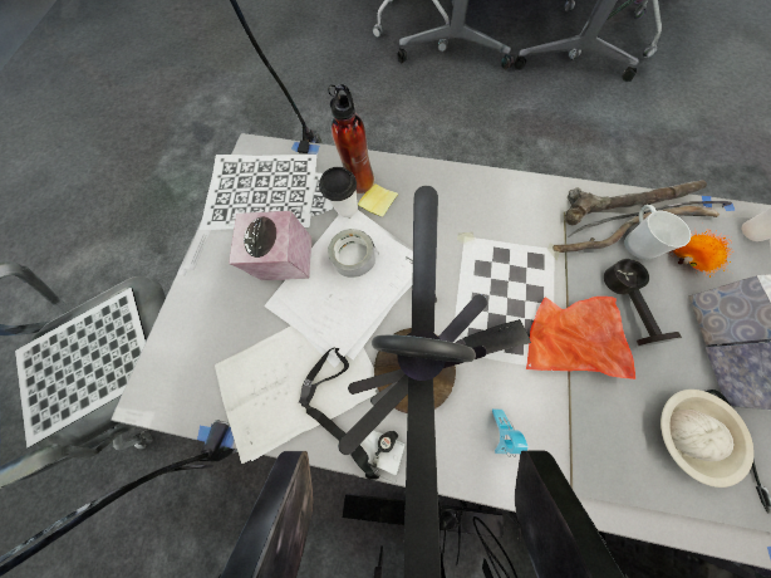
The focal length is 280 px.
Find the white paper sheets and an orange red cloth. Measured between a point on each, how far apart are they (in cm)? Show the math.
White paper sheets: at (349, 303), depth ≈ 63.6 cm
Orange red cloth: at (583, 333), depth ≈ 59.1 cm
Gap across the image ≈ 50.3 cm
Depth gap = 63.6 - 59.1 = 4.5 cm
Distance = sqrt(gap across the image^2 + depth gap^2) = sqrt(50.3^2 + 4.5^2) = 50.5 cm
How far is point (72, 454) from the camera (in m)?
0.694
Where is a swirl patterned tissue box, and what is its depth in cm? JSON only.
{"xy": [736, 321], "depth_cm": 53.9}
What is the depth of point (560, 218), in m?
0.701
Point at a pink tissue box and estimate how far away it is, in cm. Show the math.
Position in the image: (255, 241)
Opposite edges: (231, 246), (311, 246)
Apparent size = 311 - 231 = 80 px
Actual size ≈ 16.5 cm
Distance from the camera = focal length * actual size / apparent size = 280 * 16.5 / 80 = 57.8 cm
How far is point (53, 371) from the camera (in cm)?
85.4
